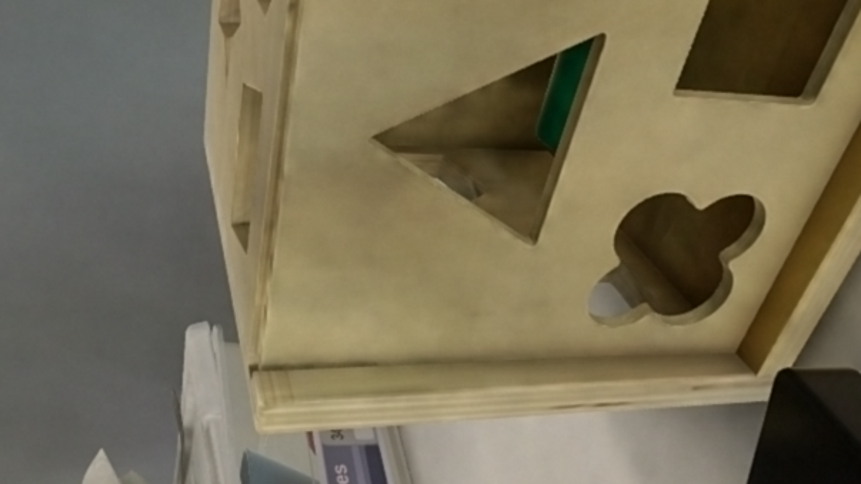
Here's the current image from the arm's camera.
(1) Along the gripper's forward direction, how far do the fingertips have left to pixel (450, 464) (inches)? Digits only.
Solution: 10.3
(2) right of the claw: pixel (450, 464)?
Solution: yes
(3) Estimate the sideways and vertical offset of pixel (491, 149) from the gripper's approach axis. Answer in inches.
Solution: right: 2.3 / down: 1.5
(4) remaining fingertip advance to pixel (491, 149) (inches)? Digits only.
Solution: 8.2
